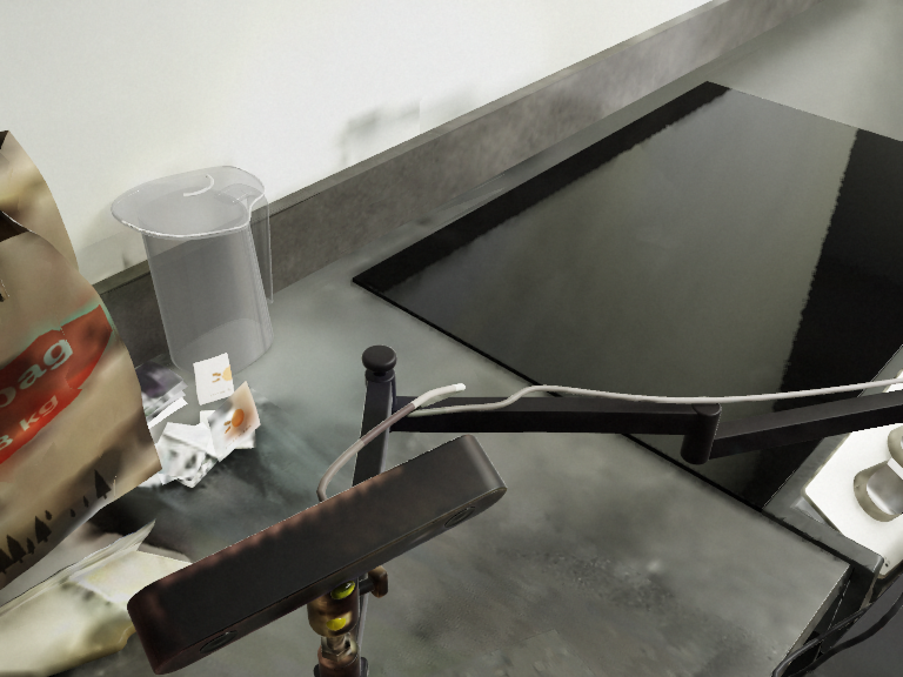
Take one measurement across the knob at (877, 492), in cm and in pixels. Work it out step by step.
Actual size ~ 4.9 cm
Endpoints: (877, 464), (877, 520)
Size in the image = 520 - 464 = 56 px
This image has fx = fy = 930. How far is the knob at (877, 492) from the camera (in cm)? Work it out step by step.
Distance from the camera = focal length * actual size / size in the image = 930 * 4.9 / 56 = 81.4 cm
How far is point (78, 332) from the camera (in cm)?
64.6
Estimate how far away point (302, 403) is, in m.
0.901
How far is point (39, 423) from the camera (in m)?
0.645
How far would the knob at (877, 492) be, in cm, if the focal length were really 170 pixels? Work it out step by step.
Distance from the camera = focal length * actual size / size in the image = 170 * 4.9 / 56 = 14.9 cm
